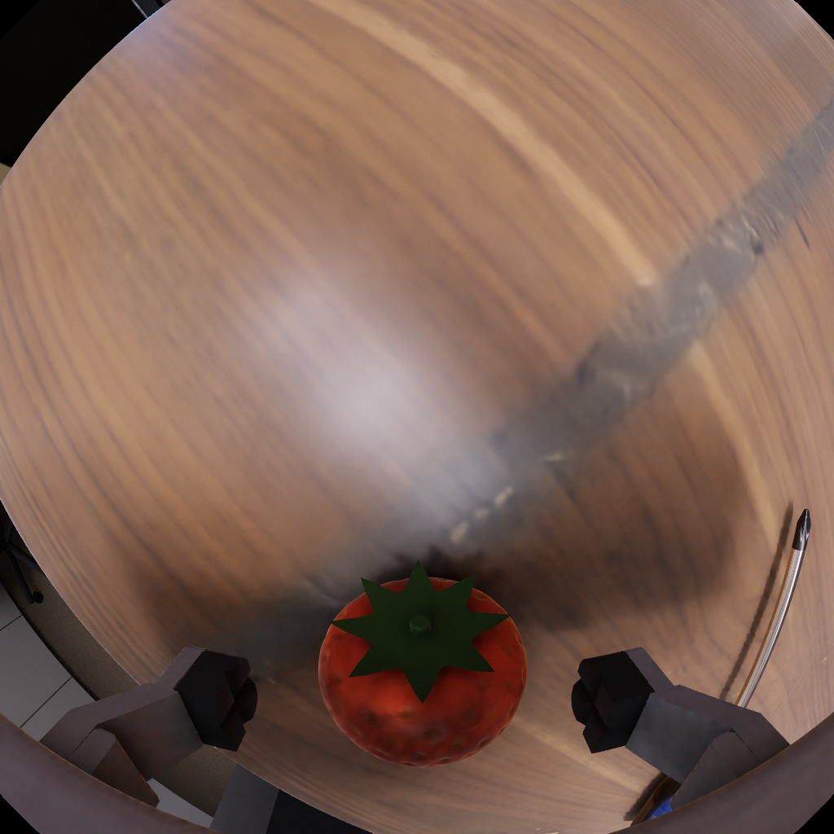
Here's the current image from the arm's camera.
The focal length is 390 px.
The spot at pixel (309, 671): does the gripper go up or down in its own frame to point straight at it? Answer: Down.
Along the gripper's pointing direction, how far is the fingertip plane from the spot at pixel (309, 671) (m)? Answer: 0.021 m.
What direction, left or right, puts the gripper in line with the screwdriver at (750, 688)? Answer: Right.
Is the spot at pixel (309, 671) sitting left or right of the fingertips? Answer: Left.
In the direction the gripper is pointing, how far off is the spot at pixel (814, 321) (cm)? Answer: 2.0 cm.
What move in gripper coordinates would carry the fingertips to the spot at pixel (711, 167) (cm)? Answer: Right: 9.2 cm, up: 13.6 cm, forward: 1.9 cm.
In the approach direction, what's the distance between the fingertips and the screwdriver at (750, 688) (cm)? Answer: 0.8 cm.
